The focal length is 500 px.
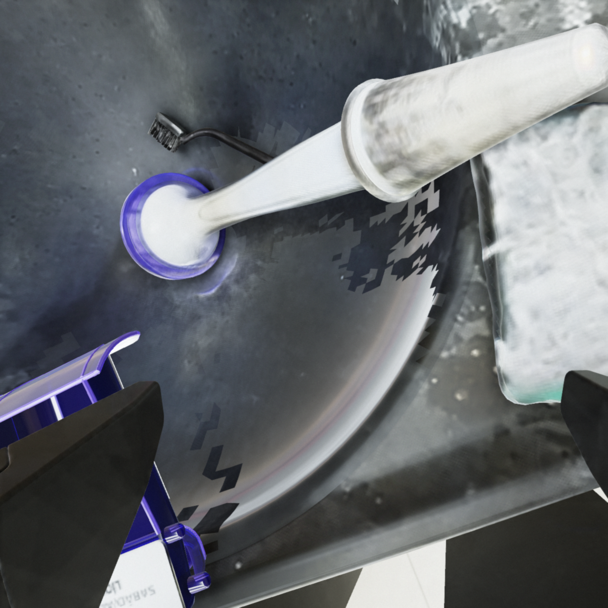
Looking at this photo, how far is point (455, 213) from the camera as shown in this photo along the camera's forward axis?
259 mm

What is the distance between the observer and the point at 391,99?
217 millimetres

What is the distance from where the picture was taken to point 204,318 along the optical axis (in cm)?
45.3

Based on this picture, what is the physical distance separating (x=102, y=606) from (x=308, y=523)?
96 mm

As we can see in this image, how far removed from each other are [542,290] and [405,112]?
0.304 feet

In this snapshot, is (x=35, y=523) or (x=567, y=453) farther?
(x=567, y=453)

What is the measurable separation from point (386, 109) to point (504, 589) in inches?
12.39

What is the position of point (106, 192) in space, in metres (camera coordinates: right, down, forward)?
(-0.188, -0.106, 0.478)

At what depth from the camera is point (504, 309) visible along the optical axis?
20.8 cm

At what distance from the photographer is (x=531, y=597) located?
0.311m

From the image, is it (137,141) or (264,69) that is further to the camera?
(137,141)

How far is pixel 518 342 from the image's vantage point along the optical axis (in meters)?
0.203

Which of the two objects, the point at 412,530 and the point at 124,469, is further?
the point at 412,530

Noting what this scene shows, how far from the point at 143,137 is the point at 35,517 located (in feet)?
1.514

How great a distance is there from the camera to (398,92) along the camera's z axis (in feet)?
0.707

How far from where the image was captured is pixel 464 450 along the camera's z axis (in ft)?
0.729

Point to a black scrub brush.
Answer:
(166, 131)

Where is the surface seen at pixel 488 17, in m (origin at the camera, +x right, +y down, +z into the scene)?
(0.089, -0.139, 0.243)
